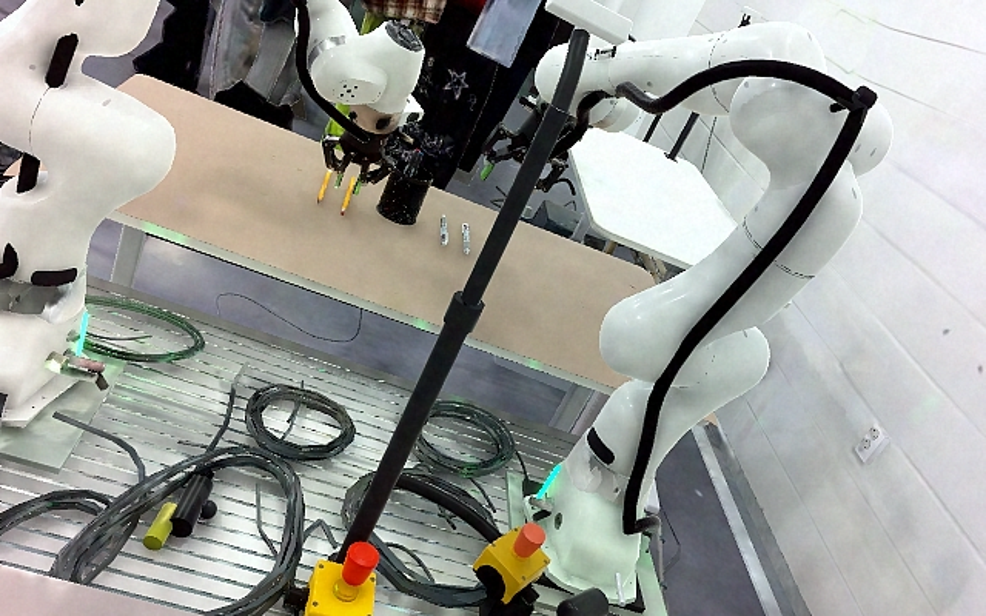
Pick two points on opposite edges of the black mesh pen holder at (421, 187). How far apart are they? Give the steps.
Actual size ~ 7.8 cm
Edge pixels: (385, 185), (423, 201)
Apparent size = sqrt((423 - 385)**2 + (201 - 185)**2) = 41 px
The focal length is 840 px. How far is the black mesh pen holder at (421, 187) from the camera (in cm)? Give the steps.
Distance = focal length * actual size / apparent size = 840 * 7.8 / 41 = 159.8 cm
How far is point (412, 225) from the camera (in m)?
1.643
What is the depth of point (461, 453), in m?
1.337
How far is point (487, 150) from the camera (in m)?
1.460
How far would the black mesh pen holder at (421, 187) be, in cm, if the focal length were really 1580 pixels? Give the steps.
Distance = focal length * actual size / apparent size = 1580 * 7.8 / 41 = 300.6 cm
